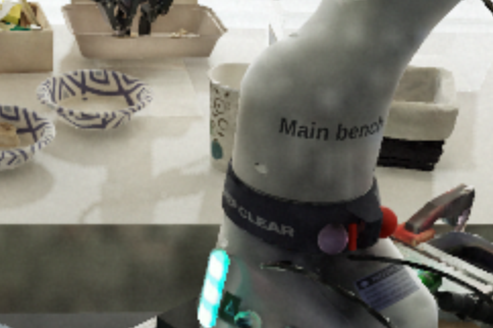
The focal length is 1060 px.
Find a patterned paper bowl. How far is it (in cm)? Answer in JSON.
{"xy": [100, 88], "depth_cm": 142.3}
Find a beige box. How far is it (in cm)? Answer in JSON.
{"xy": [5, 60], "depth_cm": 148.5}
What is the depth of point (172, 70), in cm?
153.7
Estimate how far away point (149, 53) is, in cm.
156.5
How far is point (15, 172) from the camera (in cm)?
124.1
